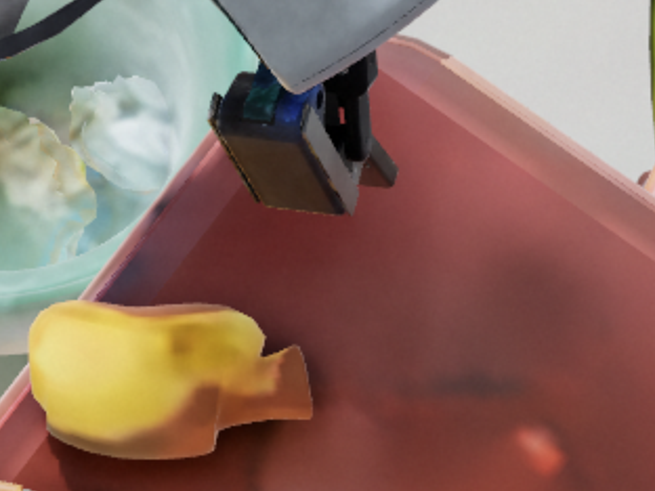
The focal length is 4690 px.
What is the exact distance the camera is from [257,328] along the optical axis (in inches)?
62.55

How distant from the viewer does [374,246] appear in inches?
63.84

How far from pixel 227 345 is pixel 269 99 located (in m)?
0.182

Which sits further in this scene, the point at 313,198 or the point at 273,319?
the point at 273,319

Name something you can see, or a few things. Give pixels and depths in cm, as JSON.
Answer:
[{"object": "crumpled waste", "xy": [19, 187], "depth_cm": 231.7}]

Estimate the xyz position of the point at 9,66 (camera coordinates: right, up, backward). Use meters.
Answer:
(-0.161, 0.091, -2.377)

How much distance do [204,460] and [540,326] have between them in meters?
0.125

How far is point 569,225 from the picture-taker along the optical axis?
63.95 inches

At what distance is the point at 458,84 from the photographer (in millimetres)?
1639

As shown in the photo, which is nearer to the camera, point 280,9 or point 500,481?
point 280,9

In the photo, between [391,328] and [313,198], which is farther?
[391,328]

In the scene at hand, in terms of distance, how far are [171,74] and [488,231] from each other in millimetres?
692

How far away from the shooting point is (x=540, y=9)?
2.418 meters

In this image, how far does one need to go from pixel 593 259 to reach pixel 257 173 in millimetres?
219

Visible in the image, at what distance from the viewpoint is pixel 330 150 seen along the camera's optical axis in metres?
1.427

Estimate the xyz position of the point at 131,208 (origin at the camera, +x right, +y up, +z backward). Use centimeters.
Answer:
(-9.8, 1.8, -234.5)

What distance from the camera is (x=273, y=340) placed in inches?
63.46

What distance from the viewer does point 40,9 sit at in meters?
2.354
